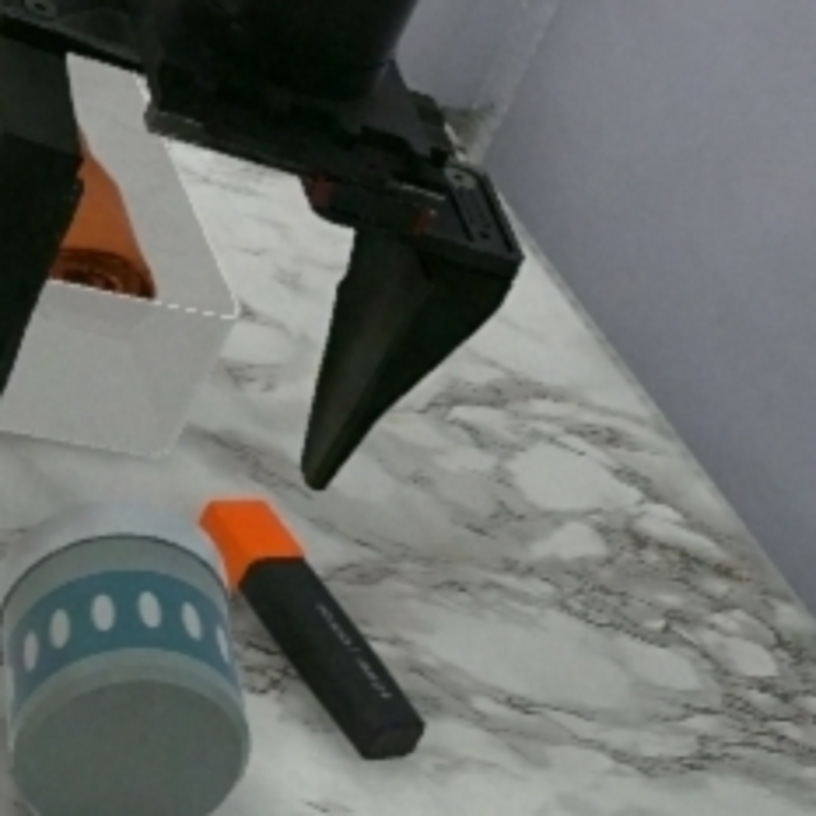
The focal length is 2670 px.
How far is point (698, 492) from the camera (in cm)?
100.7
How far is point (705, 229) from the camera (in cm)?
109.4
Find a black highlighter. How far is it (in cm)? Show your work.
Position in the image: (383, 712)
Edges: (259, 560), (406, 756)
Apparent size = √((406 - 259)² + (756 - 560)²) = 245 px
Actual size ≈ 7.7 cm
Distance from the camera = focal length · actual size / apparent size = 2670 · 7.7 / 245 = 83.9 cm
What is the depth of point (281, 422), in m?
0.917
